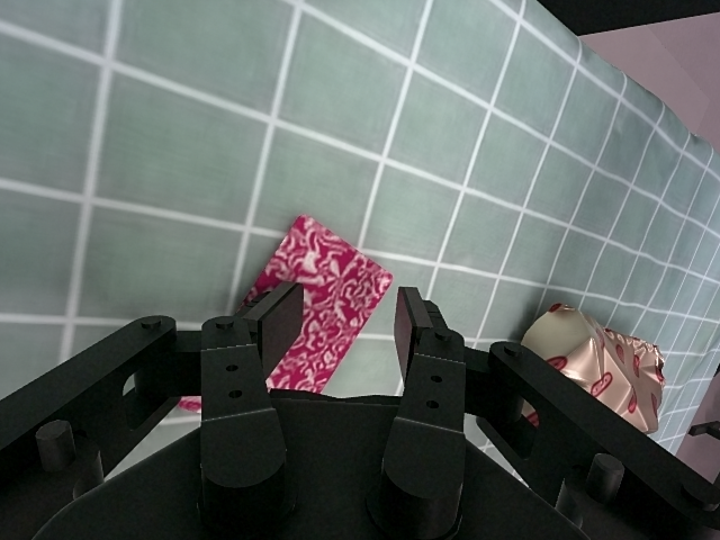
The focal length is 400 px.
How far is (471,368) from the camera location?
0.109 m

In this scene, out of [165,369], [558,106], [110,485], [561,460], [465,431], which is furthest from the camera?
[465,431]

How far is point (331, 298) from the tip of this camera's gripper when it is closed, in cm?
1.6

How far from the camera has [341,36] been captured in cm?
13.9

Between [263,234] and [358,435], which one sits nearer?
[358,435]

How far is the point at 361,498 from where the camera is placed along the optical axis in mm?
63

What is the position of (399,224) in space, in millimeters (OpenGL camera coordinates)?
(18, 20, -178)

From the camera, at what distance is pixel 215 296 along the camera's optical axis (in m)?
0.147

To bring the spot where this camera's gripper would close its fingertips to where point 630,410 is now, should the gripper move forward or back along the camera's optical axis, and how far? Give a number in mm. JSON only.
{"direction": "forward", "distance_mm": 89}

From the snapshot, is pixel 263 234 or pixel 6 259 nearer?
pixel 6 259

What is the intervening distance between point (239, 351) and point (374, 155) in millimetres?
101

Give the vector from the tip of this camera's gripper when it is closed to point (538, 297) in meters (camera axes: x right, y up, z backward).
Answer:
(0.116, -0.001, -0.095)

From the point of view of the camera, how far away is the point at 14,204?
0.110 meters

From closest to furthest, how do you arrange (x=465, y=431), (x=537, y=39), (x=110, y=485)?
(x=110, y=485), (x=537, y=39), (x=465, y=431)

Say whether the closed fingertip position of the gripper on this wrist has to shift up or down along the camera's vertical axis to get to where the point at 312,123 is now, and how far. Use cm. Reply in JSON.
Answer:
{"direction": "up", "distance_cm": 6.8}

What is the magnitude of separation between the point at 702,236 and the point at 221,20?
403 millimetres

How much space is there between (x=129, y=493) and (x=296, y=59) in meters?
0.128

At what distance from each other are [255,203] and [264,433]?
0.097m

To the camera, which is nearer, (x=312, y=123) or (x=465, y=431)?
(x=312, y=123)

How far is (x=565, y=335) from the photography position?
22.5cm

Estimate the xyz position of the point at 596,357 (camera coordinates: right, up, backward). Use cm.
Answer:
(13.0, -4.8, -22.0)

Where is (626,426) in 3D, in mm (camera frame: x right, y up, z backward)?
(55, -32, -83)

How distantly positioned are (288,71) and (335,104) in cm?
2.0

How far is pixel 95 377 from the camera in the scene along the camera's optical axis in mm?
85

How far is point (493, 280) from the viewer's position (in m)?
0.223

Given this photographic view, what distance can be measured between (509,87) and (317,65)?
3.78 inches

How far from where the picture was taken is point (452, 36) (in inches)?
6.36
